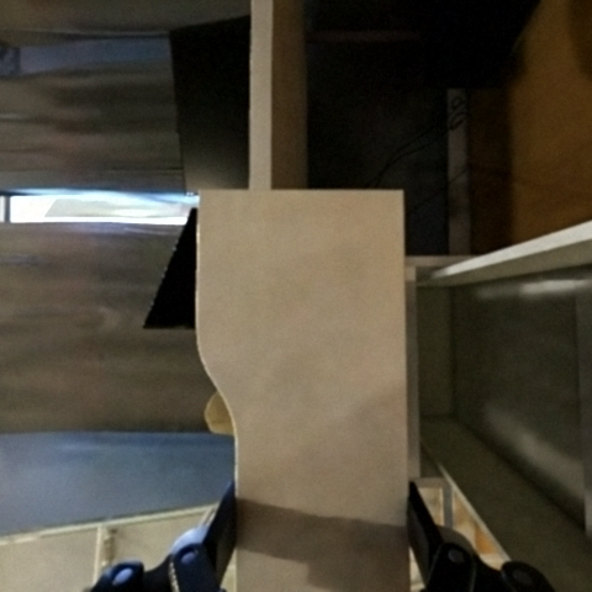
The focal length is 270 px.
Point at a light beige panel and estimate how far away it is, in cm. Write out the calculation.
Location: (275, 353)
Edges: (219, 392), (406, 389)
Size in the image = √((406 - 219)² + (392 - 389)²) = 187 px
Physical size ≈ 9.1 cm
Depth = focal length × physical size / size in the image = 270 × 9.1 / 187 = 13.1 cm
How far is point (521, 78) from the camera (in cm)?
84.4
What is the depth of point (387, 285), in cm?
13.2
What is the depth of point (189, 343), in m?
1.060
